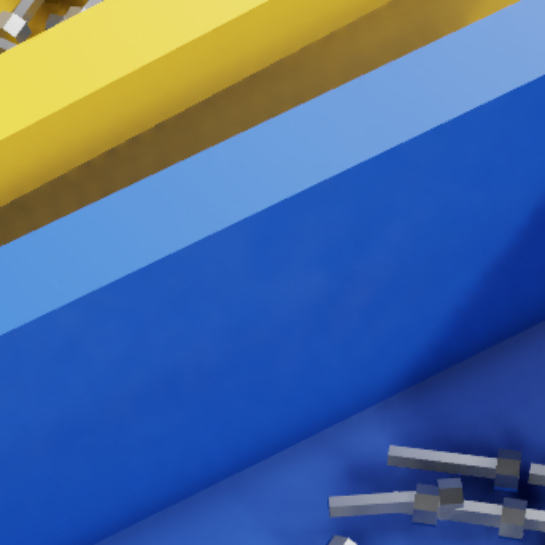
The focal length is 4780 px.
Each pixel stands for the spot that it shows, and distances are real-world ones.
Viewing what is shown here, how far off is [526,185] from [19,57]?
68mm

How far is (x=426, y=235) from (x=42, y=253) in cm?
5.6

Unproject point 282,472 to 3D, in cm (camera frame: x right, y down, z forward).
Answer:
(0.1, 2.6, 62.3)

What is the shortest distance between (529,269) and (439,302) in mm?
14

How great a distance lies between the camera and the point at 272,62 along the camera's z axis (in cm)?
60.3

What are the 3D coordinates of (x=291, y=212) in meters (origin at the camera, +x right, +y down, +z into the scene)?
(0.002, -0.007, 0.578)

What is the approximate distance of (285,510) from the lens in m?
0.619

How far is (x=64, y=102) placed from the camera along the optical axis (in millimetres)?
582

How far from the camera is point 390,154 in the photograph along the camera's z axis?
58.0cm

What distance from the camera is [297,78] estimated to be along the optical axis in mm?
626

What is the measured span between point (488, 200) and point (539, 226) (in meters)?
0.015

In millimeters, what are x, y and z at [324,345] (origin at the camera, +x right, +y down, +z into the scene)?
(7, 9, 609)

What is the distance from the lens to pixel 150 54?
0.586 meters

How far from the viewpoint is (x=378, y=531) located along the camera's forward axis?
618 mm

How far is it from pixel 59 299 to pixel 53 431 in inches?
1.06

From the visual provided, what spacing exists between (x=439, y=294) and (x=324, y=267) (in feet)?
0.087

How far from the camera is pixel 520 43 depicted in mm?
588

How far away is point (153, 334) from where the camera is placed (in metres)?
0.583
